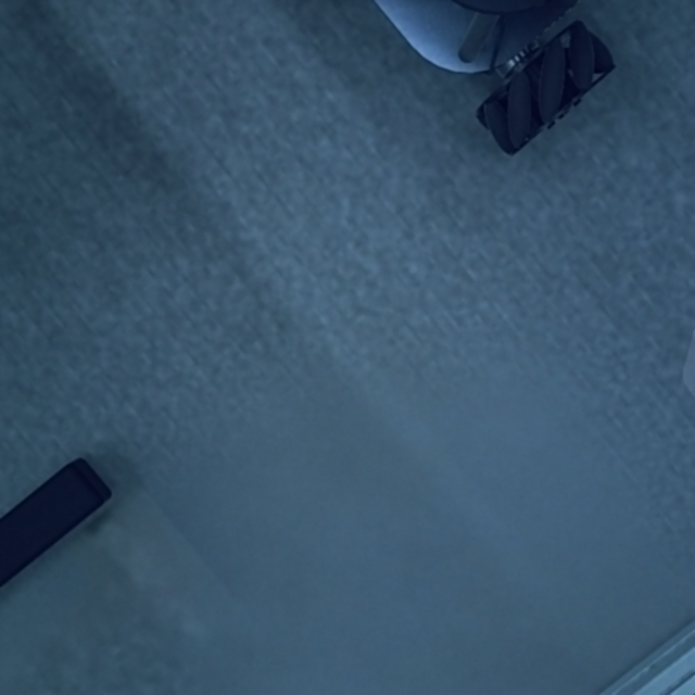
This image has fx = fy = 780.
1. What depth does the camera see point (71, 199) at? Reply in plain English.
0.947 metres from the camera.
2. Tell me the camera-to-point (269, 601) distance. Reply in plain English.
I'd estimate 0.980 metres.
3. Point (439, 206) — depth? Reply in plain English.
Roughly 0.950 metres from the viewpoint.
